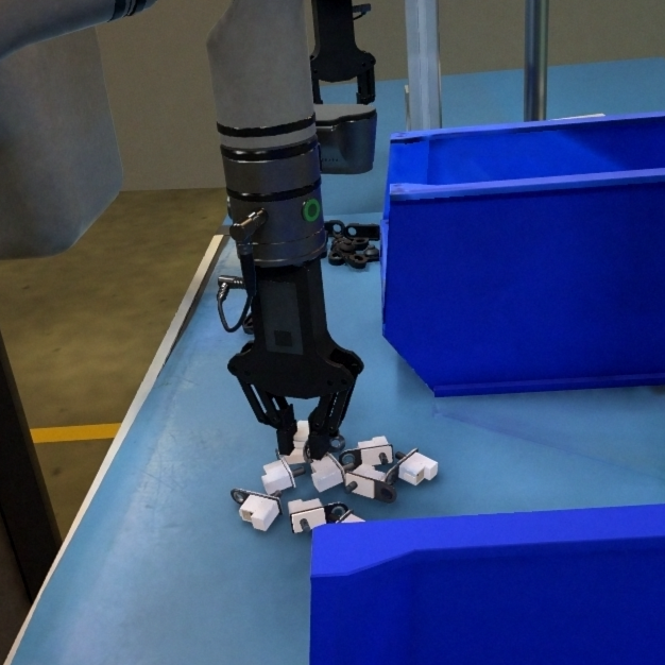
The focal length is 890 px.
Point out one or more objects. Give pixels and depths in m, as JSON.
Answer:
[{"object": "blue bin", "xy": [573, 228], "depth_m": 0.690}]

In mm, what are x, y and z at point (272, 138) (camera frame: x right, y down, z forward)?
(-34, -108, 501)

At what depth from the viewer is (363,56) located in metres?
1.062

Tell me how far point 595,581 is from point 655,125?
61.0cm

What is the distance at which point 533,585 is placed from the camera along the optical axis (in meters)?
0.323

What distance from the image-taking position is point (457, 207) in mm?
687

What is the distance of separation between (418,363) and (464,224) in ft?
0.416

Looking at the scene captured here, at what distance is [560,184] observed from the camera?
66.4 centimetres

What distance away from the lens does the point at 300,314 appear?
1.840ft

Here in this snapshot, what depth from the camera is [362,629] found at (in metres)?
0.320

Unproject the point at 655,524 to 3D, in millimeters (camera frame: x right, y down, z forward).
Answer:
(116, 69, 315)

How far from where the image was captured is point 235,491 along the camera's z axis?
0.633 metres

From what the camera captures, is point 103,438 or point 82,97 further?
point 103,438

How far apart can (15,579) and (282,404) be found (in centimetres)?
57.4

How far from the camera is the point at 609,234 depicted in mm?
689

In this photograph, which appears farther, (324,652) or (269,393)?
(269,393)

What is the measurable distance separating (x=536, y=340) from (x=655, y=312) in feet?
0.316

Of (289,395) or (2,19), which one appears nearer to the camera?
(2,19)
